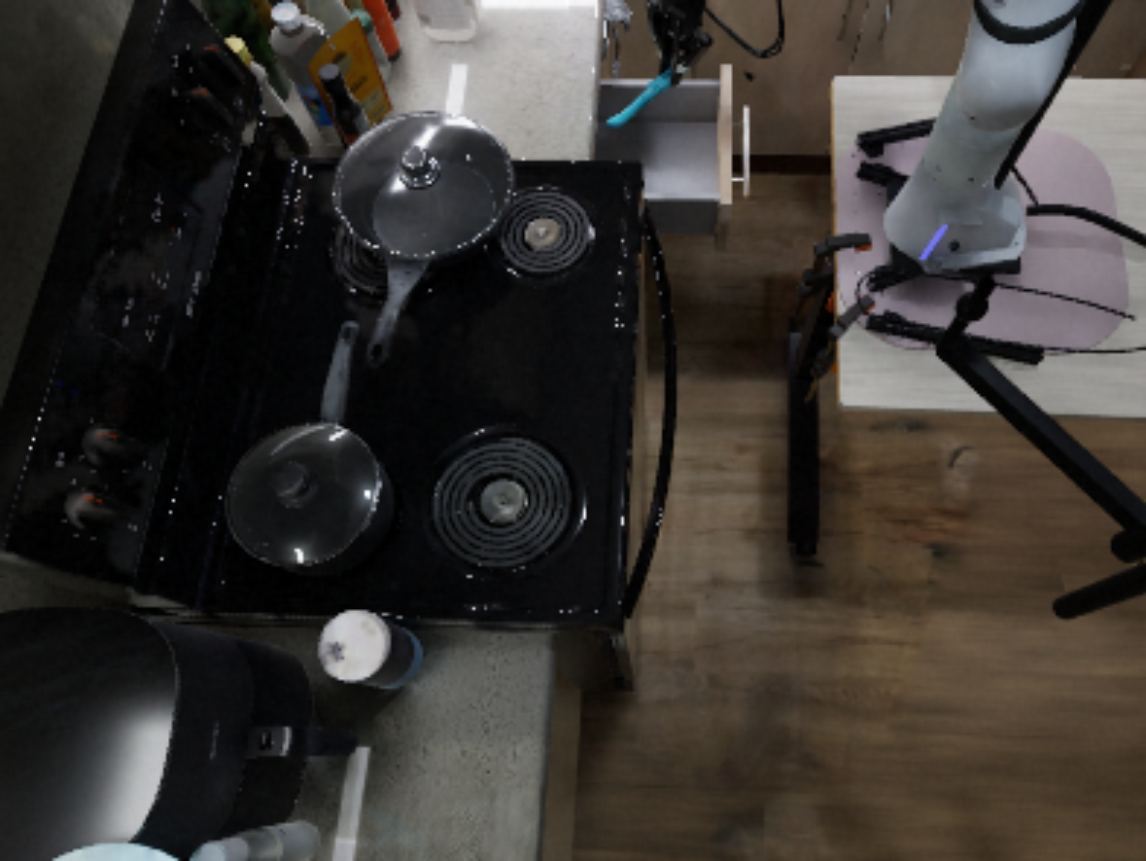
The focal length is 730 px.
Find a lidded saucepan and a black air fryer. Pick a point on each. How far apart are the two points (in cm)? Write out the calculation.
Lidded saucepan: pixel (319, 506), depth ≈ 89.6 cm
Black air fryer: pixel (191, 751), depth ≈ 72.8 cm
Difference in the image plane ≈ 25.9 cm
Depth difference = 89.6 - 72.8 = 16.8 cm
Straight-line distance = √(difference in the image plane² + depth difference²) = √(25.9² + 16.8²) = 30.9 cm
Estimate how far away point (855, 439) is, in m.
2.01
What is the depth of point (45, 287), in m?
0.80
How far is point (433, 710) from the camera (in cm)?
98.3
